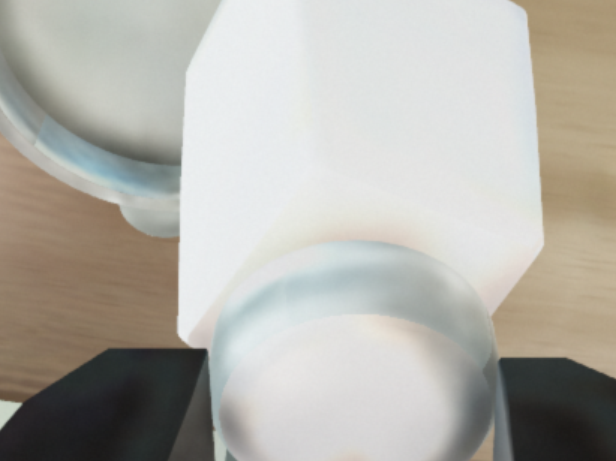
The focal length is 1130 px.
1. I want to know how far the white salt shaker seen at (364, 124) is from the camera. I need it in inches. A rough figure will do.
about 4 inches
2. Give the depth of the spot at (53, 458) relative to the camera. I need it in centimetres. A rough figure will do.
about 9 centimetres
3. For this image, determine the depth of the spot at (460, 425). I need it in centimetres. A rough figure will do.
about 10 centimetres
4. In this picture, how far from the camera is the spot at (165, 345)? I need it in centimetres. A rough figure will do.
about 35 centimetres
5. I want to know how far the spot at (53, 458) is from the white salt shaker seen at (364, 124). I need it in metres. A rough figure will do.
about 0.04 metres
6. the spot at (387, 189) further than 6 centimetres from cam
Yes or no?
yes
